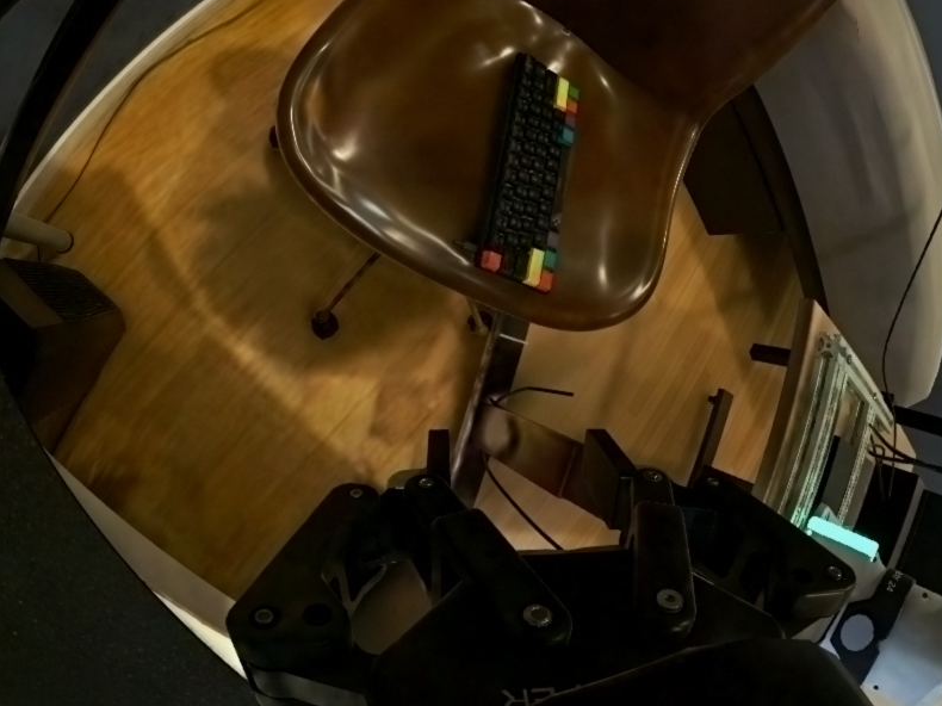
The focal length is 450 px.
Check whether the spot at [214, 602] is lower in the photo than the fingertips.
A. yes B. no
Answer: A. yes
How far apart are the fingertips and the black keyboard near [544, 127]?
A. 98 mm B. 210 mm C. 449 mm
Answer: C. 449 mm
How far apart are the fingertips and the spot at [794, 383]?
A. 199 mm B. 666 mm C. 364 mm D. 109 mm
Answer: C. 364 mm
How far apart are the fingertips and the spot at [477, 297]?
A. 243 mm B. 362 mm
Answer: B. 362 mm
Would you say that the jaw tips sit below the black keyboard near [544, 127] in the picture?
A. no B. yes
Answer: B. yes
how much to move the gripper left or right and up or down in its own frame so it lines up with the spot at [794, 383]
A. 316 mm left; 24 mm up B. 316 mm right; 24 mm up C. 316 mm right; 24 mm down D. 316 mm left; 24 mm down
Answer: C. 316 mm right; 24 mm down
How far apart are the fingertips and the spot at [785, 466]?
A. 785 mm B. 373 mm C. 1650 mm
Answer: B. 373 mm
